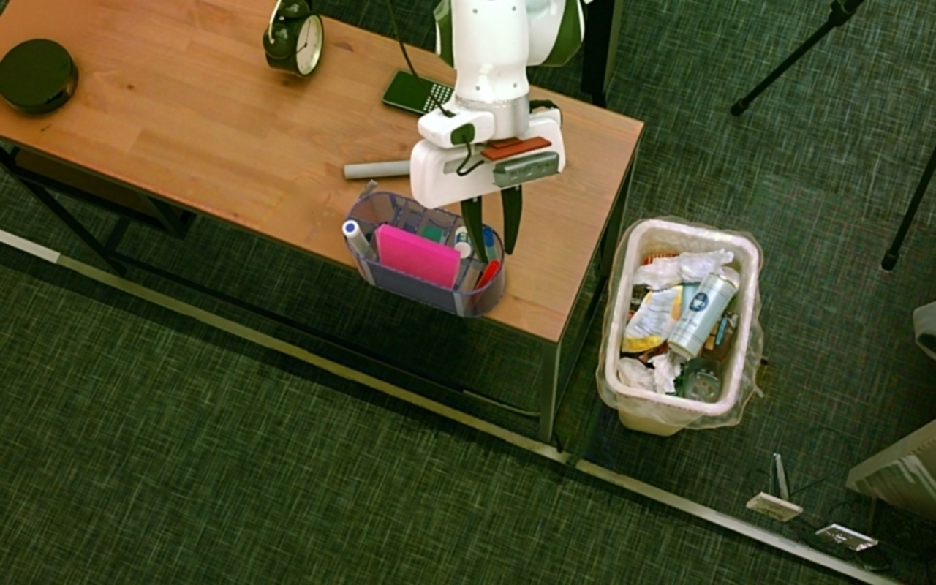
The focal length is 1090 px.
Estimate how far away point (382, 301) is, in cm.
231.8
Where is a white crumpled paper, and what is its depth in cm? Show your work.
Pixel: (699, 268)
Opposite edges: (634, 277), (731, 259)
Size in the image = sqrt((731 - 634)^2 + (277 - 259)^2) = 99 px
Actual size ≈ 17.1 cm
Distance from the camera = focal length * actual size / size in the image = 1090 * 17.1 / 99 = 188.3 cm
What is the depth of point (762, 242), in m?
2.315
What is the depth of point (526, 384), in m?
2.244
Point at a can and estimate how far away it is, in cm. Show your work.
Pixel: (706, 303)
Opposite edges: (678, 353), (724, 277)
Size in the image = sqrt((724 - 678)^2 + (353 - 277)^2) = 89 px
Actual size ≈ 15.2 cm
Distance from the camera = focal length * actual size / size in the image = 1090 * 15.2 / 89 = 186.2 cm
